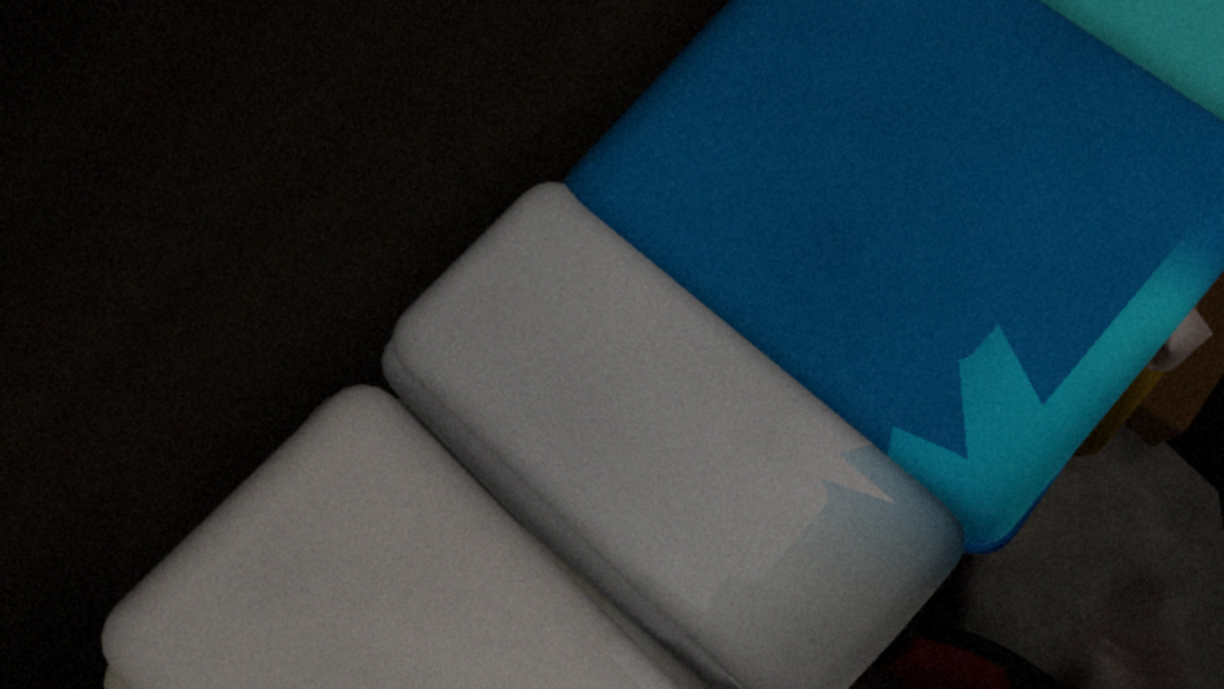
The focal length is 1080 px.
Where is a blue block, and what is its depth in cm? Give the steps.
Pixel: (961, 238)
Edge pixels: (723, 4), (1139, 371)
Span in the image = sqrt((1139 - 723)^2 + (371 - 4)^2) = 555 px
True span ≈ 19.3 cm
Distance = focal length * true span / span in the image = 1080 * 19.3 / 555 = 37.6 cm
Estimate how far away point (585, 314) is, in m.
0.375
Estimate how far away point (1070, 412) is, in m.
0.350
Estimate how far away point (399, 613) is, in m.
0.335
